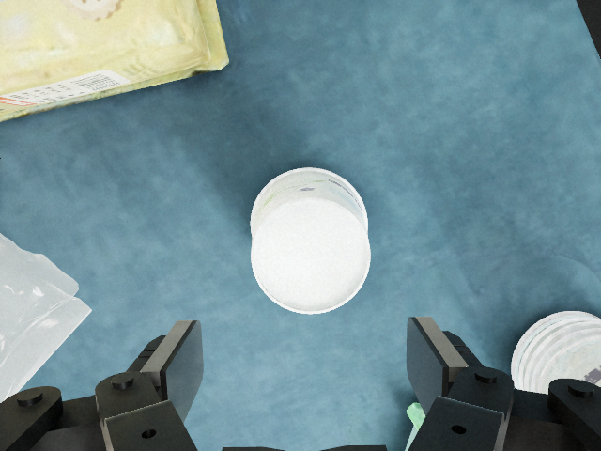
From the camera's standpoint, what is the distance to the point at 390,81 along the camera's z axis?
0.27m

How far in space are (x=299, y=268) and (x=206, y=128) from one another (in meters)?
0.12

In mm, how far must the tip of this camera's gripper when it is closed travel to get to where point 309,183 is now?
99

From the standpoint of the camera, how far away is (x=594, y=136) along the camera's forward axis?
269 mm

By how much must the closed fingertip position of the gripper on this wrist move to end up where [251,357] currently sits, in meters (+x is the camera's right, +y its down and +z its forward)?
(-0.034, 0.047, 0.144)

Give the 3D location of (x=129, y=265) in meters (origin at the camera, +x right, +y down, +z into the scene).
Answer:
(-0.110, 0.025, 0.285)

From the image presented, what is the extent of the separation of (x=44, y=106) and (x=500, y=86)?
0.27m

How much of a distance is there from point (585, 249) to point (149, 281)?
0.908 feet

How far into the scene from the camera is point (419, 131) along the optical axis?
26.9 cm

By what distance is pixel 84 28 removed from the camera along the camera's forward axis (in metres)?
0.21

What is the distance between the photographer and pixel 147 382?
10.5 cm

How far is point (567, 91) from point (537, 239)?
0.09 m

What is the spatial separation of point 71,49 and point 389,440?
0.982 ft

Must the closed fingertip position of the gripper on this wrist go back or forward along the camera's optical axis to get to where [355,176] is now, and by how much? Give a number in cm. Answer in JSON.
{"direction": "forward", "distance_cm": 12.4}

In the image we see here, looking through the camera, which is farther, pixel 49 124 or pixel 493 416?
pixel 49 124

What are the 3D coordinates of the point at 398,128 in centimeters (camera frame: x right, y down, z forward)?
(5.9, -5.9, 26.9)

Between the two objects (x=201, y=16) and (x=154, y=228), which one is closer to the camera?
(x=201, y=16)

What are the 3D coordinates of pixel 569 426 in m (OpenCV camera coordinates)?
(0.055, 0.041, 0.092)

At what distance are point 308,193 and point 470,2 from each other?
157 millimetres

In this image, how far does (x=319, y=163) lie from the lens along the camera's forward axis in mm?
273

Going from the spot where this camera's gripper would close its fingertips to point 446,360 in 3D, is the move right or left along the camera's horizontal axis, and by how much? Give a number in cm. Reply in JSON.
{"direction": "right", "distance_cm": 3.6}

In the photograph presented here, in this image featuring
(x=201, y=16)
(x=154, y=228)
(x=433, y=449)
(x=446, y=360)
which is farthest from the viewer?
(x=154, y=228)

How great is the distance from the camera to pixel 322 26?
0.854 ft

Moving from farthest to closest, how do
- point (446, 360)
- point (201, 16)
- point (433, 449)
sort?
1. point (201, 16)
2. point (446, 360)
3. point (433, 449)

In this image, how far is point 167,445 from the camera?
0.246 feet

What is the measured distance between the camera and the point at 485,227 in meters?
0.28

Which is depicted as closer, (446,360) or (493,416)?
(493,416)
